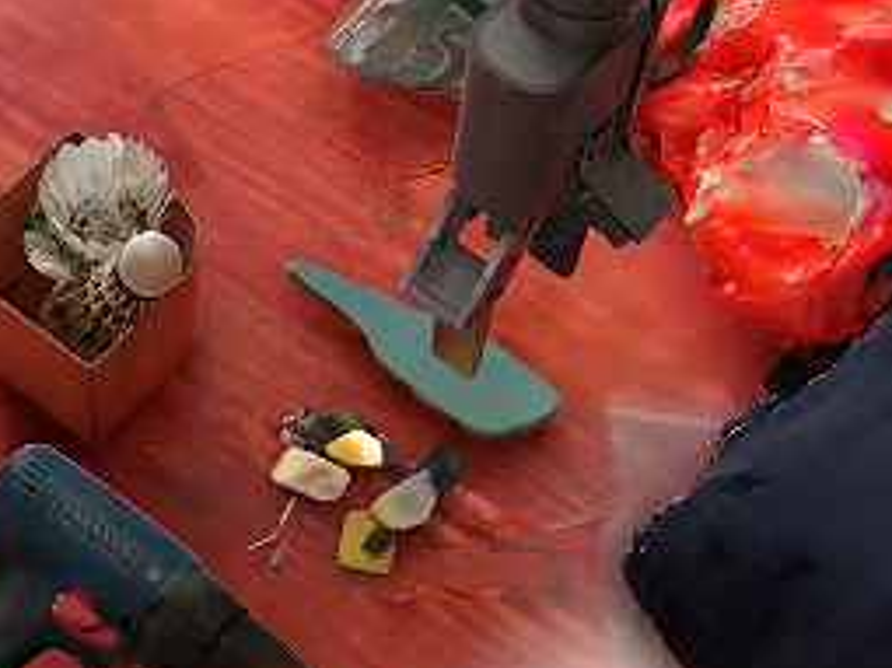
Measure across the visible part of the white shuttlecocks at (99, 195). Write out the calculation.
Physical size ≈ 7.6 cm
Opposite edges: (24, 244), (160, 157)
Apparent size = sqrt((160 - 24)^2 + (244 - 157)^2) = 161 px
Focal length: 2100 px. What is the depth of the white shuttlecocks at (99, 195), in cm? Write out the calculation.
Distance from the camera = focal length * physical size / apparent size = 2100 * 7.6 / 161 = 99.1 cm
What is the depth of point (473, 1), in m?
1.063
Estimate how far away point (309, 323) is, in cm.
100.1
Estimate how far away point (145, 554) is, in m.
0.866
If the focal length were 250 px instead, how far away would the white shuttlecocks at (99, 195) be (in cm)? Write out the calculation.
Distance from the camera = focal length * physical size / apparent size = 250 * 7.6 / 161 = 11.8 cm
